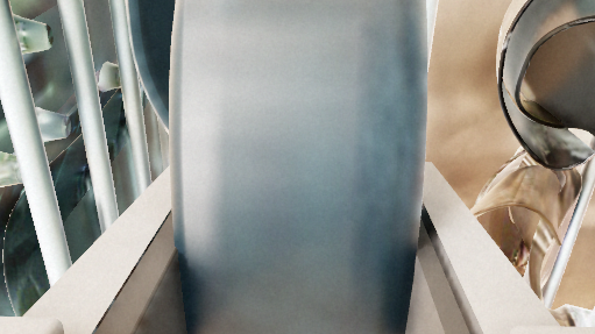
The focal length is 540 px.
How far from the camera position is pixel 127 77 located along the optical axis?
314mm

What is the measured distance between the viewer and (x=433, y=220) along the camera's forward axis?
0.200 feet

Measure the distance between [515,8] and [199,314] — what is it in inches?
12.76

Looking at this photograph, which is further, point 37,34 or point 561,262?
point 561,262

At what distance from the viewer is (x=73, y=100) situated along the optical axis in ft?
0.965

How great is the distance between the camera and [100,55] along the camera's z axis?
12.81 inches

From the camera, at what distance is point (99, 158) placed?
0.896ft

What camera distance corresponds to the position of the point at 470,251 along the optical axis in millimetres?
54

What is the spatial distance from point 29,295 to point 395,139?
9.77 inches

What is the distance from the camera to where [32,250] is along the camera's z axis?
0.245 m

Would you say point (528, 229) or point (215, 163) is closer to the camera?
point (215, 163)

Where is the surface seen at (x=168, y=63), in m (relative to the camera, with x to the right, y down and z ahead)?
(-0.045, -0.036, 0.189)

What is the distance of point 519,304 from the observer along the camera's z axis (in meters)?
0.045

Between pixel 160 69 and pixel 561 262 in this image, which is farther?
pixel 561 262

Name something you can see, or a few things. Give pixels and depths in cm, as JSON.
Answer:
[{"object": "metal shoe rack", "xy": [47, 206], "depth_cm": 21.7}, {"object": "dark sandal", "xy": [557, 69], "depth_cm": 35.2}]

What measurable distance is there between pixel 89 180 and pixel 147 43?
126 mm

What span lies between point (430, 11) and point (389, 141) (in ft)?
0.436

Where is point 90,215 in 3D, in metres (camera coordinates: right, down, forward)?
(-0.109, 0.026, 0.283)
